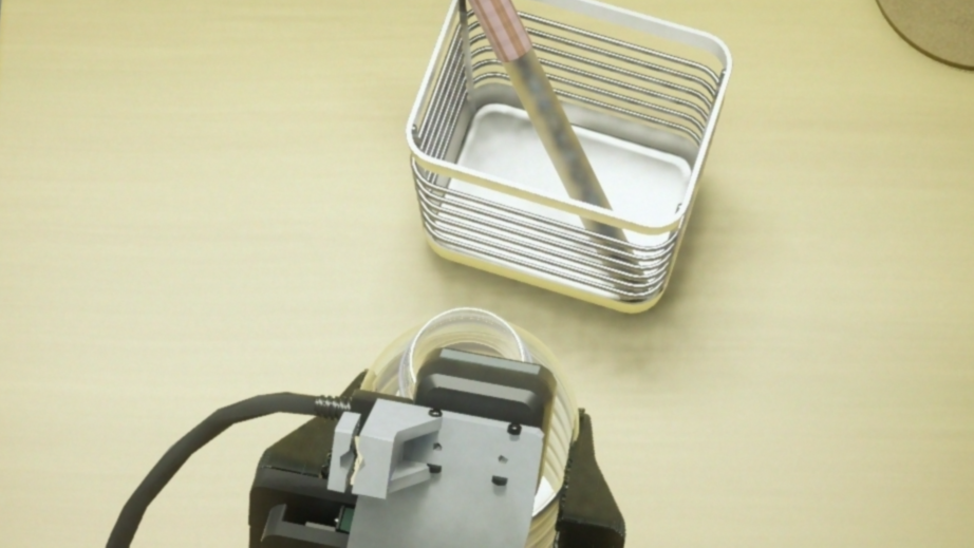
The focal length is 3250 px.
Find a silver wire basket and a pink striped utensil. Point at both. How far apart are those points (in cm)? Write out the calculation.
Silver wire basket: at (516, 206), depth ≈ 127.1 cm
Pink striped utensil: at (542, 102), depth ≈ 120.7 cm
Offset in the image plane ≈ 3.9 cm
Depth offset = 127.1 - 120.7 = 6.4 cm
Distance = √(offset in the image plane² + depth offset²) = √(3.9² + 6.4²) = 7.5 cm
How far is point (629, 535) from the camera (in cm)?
122.4
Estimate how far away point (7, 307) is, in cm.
126.2
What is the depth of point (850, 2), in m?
1.308
